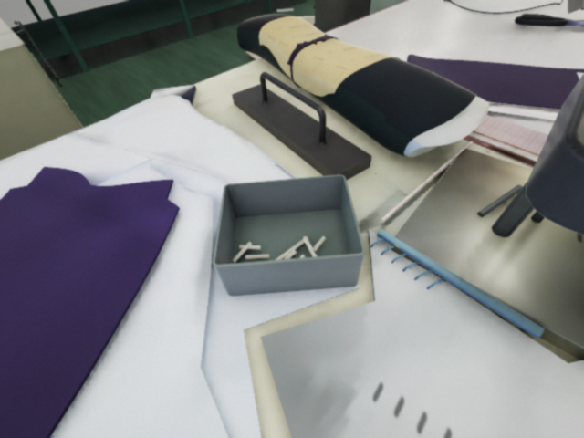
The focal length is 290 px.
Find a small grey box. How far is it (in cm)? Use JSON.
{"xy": [274, 221], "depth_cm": 29.0}
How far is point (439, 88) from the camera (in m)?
0.333
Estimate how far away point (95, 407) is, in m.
0.188
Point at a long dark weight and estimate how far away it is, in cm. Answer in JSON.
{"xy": [337, 158], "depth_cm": 33.2}
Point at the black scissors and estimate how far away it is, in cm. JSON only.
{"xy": [556, 22], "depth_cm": 58.0}
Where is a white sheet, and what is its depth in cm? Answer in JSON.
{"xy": [175, 123], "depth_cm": 41.2}
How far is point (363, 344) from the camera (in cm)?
20.6
